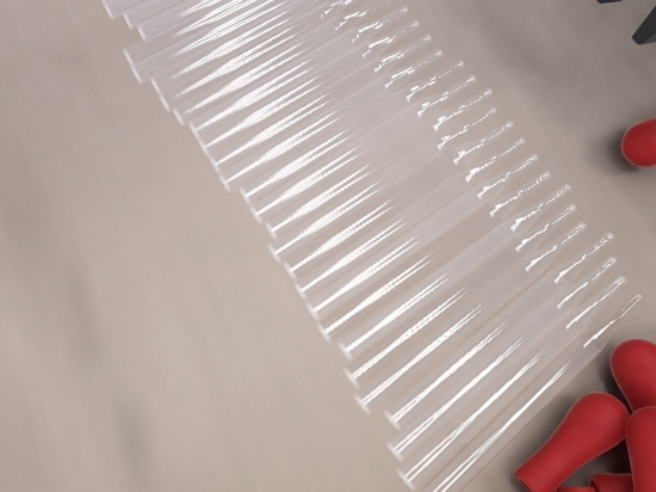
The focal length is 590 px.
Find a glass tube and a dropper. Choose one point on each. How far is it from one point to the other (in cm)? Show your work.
Glass tube: pixel (350, 253), depth ~ 19.5 cm
Dropper: pixel (642, 141), depth ~ 19.2 cm
Gap across the image ~ 10.2 cm
Depth gap = 19.5 - 19.2 = 0.3 cm
Straight-line distance = sqrt(gap across the image**2 + depth gap**2) = sqrt(10.2**2 + 0.3**2) = 10.2 cm
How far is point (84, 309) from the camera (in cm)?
20.6
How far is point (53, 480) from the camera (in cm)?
19.0
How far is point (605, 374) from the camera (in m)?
0.18
